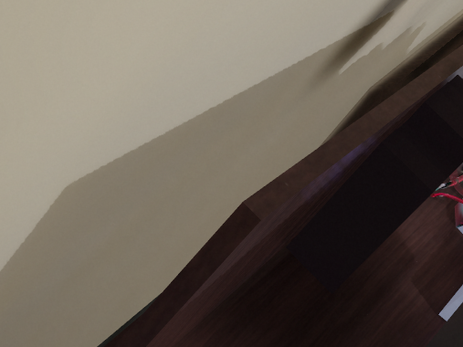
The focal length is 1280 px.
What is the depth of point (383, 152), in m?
1.358
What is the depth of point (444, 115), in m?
1.391
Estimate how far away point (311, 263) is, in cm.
147.9
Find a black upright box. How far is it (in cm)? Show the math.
Position in the image: (352, 223)
Opposite edges: (368, 156), (419, 207)
Apparent span = √((419 − 368)² + (207 − 156)²) = 72 px
Real span ≈ 7.6 cm
Depth = focal length × real span / apparent span = 1280 × 7.6 / 72 = 135.1 cm
